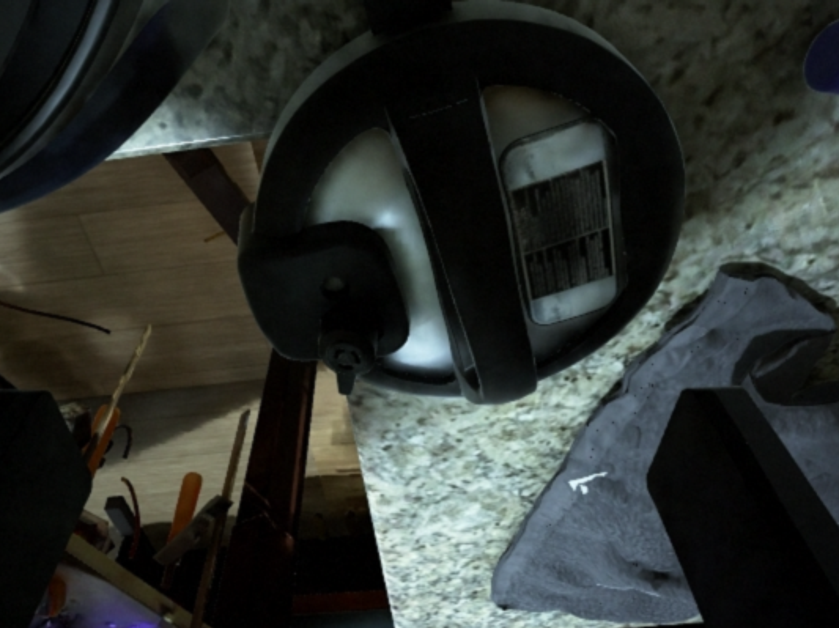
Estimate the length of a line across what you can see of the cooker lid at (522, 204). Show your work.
True span ≈ 20.8 cm
Endpoints: (258, 185), (682, 217)
Span in pixels = √((682 - 258)² + (217 - 185)²) = 425 px
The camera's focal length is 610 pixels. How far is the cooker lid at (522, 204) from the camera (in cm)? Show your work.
Distance = focal length · true span / span in pixels = 610 · 20.8 / 425 = 29.9 cm
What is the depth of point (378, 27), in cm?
27.3
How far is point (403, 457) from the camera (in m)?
0.47
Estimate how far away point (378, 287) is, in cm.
30.1
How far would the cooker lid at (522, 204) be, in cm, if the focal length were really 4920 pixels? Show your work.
Distance = focal length · true span / span in pixels = 4920 · 20.8 / 425 = 240.8 cm
